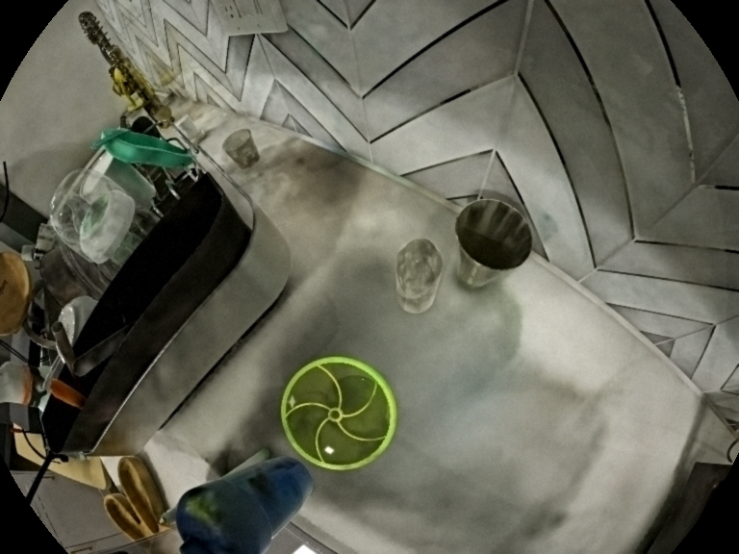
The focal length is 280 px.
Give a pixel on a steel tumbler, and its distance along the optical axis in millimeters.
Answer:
(508, 241), 233 millimeters

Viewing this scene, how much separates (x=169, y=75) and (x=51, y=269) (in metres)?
0.62

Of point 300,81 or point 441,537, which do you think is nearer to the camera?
point 441,537

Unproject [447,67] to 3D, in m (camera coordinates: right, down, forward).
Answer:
(0.060, -0.160, 0.169)

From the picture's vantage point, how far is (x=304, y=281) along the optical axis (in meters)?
0.31

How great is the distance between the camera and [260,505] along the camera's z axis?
0.429 ft

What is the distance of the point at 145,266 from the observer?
0.16m

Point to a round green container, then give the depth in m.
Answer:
[318, 404], 0.170 m

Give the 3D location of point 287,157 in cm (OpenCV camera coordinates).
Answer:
(-12.3, -18.0, 38.5)

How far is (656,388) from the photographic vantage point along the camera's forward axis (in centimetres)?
20.0

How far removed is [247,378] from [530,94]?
14.29 inches

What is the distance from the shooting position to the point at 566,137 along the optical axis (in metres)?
0.15

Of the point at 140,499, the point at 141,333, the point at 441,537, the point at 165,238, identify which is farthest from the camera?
the point at 140,499

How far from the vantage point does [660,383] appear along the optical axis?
0.657 feet

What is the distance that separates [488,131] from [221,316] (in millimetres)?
257

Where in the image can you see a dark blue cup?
(281,473)

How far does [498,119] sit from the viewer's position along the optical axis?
0.18 m

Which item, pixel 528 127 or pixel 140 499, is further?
pixel 140 499

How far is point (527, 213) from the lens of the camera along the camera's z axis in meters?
0.24

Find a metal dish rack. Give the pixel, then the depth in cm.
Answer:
[174, 303], 14.6 cm

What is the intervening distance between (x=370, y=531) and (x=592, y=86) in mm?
406
